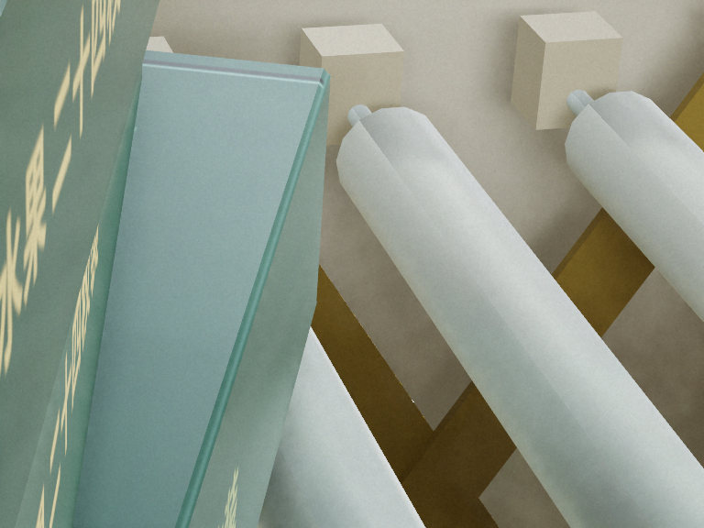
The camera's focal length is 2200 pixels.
What's nearer the camera in this picture, the spot at column 425, row 242 or the spot at column 362, row 248?
spot at column 425, row 242
Please give distance of the spot at column 20, row 117 from the spot at column 425, row 242. (in cm)
39.7
If I'm looking through this camera, how far away is the spot at column 258, row 345? (in cm)
44.2
does the spot at column 342, row 90 sit closer to the lens than the spot at column 20, row 117 does
No
Estimate depth: the spot at column 230, row 210. (in cm)
46.7
Depth reading at the spot at column 177, row 378? (in cm)
40.5
